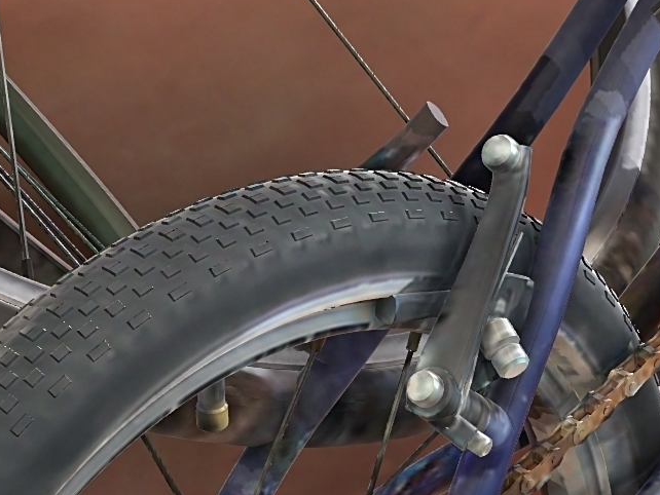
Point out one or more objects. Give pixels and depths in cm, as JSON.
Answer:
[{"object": "blue bike", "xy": [634, 477], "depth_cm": 104.2}]

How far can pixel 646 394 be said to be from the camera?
1.026 metres

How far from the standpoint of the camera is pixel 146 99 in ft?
5.110

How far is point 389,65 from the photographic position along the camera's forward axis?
154.9 centimetres

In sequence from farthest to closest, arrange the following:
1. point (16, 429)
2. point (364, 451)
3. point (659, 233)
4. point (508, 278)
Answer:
point (364, 451), point (659, 233), point (508, 278), point (16, 429)

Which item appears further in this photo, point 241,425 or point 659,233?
point 659,233

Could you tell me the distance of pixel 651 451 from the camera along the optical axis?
1.039 metres

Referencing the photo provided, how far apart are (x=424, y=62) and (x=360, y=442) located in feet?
1.785

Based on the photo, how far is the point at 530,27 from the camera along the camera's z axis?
155.5 centimetres

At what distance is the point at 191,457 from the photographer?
4.445 ft

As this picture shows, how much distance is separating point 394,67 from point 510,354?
2.099ft

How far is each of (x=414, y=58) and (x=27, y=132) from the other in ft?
0.681

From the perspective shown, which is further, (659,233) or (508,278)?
(659,233)

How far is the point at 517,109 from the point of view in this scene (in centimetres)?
98.6

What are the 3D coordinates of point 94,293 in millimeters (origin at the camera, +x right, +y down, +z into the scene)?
(-69, 13, 864)

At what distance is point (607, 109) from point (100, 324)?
203mm

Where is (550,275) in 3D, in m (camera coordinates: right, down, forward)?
(0.071, 0.009, 0.957)

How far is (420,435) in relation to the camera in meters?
1.344
